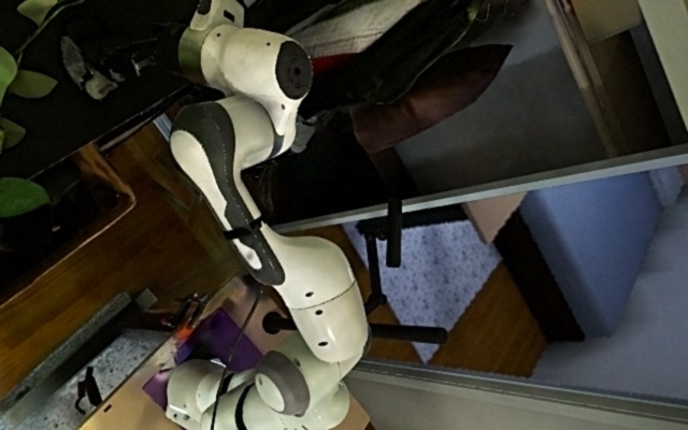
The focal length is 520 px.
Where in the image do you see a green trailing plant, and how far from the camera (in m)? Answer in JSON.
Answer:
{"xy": [31, 81], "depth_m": 0.785}

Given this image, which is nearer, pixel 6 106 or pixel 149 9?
pixel 6 106

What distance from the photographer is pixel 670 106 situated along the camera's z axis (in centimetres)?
172.6

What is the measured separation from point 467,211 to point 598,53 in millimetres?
577

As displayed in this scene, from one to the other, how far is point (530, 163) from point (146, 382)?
1.658 meters

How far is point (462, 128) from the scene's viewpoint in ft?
7.461

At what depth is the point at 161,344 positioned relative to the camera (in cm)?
137.6

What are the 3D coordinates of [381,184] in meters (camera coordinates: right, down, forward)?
(0.177, -0.146, 2.498)

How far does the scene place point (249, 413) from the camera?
1.005 m

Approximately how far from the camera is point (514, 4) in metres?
1.825

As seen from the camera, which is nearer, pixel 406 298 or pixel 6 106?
pixel 6 106

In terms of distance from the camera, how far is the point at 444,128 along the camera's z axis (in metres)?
2.333

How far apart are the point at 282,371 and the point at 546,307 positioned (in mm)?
1113

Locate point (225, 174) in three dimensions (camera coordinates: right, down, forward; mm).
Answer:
(-146, -50, 646)

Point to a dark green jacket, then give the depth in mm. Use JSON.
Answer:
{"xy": [439, 38], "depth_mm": 1486}

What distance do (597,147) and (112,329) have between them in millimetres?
2014

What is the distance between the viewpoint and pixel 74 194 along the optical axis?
3.222ft

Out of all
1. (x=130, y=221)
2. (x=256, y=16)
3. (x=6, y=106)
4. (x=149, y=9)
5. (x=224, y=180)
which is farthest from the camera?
(x=130, y=221)

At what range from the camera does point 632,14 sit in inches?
53.02
